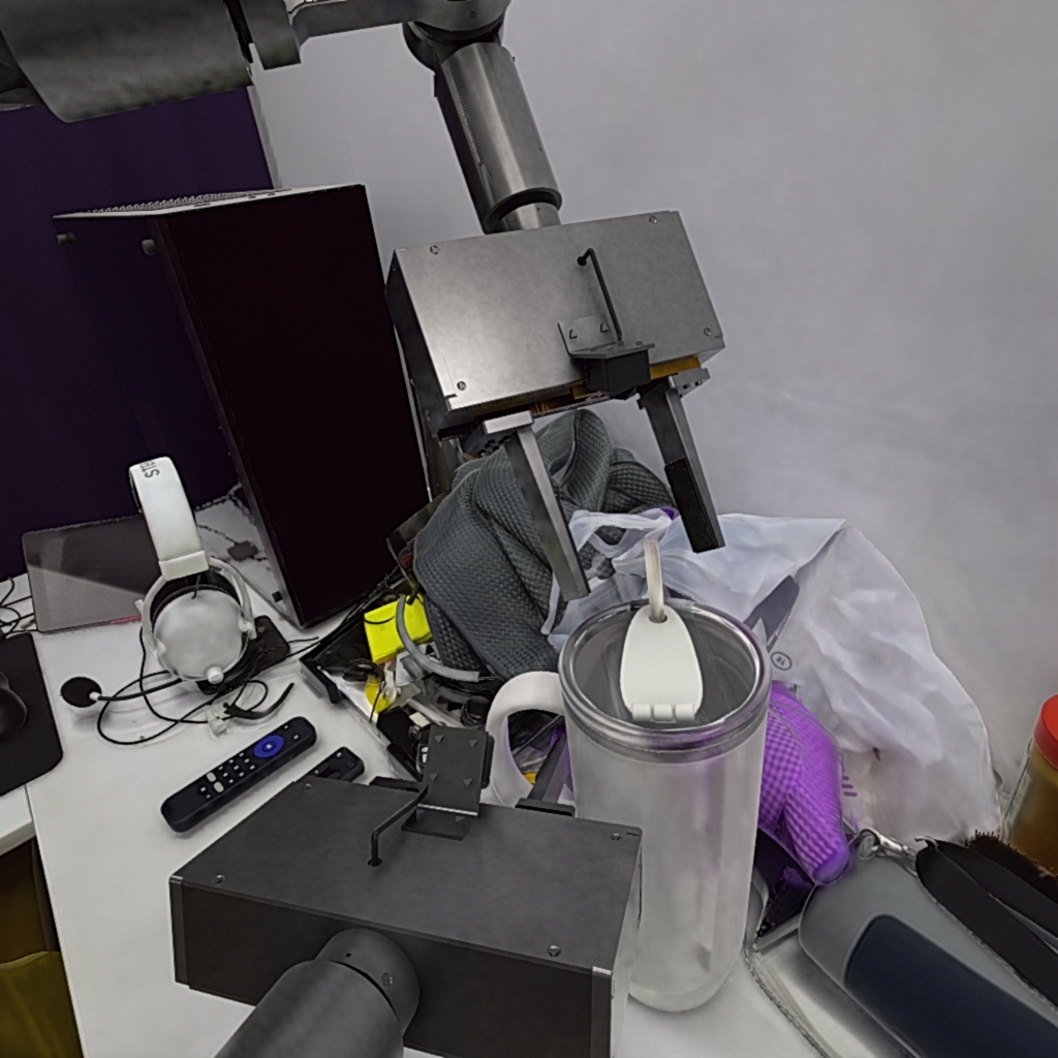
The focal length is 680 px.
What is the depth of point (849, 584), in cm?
49.3
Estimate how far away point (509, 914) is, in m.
0.229
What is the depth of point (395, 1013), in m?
0.209
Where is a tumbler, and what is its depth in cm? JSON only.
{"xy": [636, 666], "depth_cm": 32.8}
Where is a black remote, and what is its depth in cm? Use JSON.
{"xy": [273, 749], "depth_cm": 63.2}
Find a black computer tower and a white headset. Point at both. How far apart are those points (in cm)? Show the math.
Black computer tower: pixel (289, 304), depth: about 68.6 cm
White headset: pixel (182, 619), depth: about 66.7 cm
Gap across the image: about 33.3 cm
Depth gap = 68.6 - 66.7 = 1.9 cm
Straight-line distance = sqrt(gap across the image^2 + depth gap^2) = sqrt(33.3^2 + 1.9^2) = 33.4 cm
